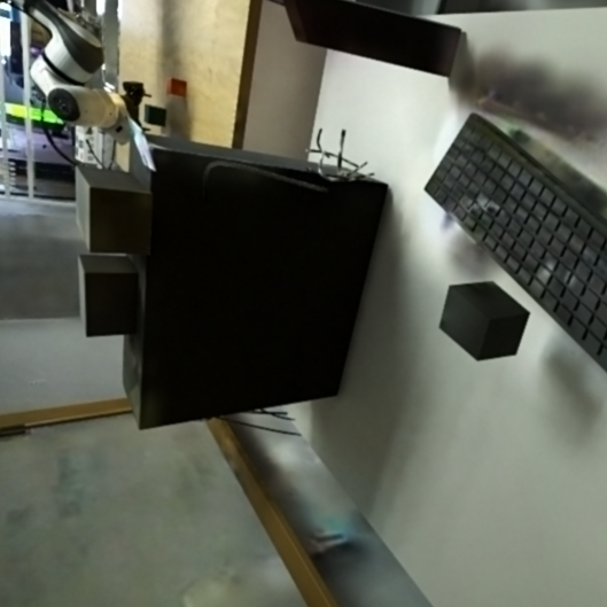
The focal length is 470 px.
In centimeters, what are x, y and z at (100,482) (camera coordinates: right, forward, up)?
(-39.5, 96.8, -35.5)

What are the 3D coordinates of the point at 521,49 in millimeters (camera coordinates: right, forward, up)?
(292, 610, 338)

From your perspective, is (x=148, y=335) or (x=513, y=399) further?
(x=148, y=335)

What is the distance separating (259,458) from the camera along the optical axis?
1.112 metres

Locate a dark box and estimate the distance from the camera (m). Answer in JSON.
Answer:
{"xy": [119, 205], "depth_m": 0.646}

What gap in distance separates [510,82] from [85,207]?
0.595 metres

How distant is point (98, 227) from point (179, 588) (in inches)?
22.99

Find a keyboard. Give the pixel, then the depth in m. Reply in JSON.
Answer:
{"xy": [544, 242], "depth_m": 0.553}

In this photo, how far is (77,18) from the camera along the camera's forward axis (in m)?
2.230

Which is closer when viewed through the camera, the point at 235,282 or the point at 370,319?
the point at 235,282

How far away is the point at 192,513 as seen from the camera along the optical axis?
3.039 feet

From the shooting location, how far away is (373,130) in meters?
0.887

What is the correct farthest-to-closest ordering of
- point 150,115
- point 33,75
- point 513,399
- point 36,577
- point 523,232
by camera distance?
point 150,115 > point 33,75 > point 36,577 > point 513,399 > point 523,232

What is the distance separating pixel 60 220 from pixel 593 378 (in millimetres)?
2531

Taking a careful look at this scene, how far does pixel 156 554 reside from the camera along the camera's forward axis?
0.835 m

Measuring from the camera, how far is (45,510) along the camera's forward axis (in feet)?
2.927

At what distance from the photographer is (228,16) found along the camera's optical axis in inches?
41.22

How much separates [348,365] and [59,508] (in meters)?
0.595

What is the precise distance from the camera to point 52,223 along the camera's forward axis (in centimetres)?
242.9
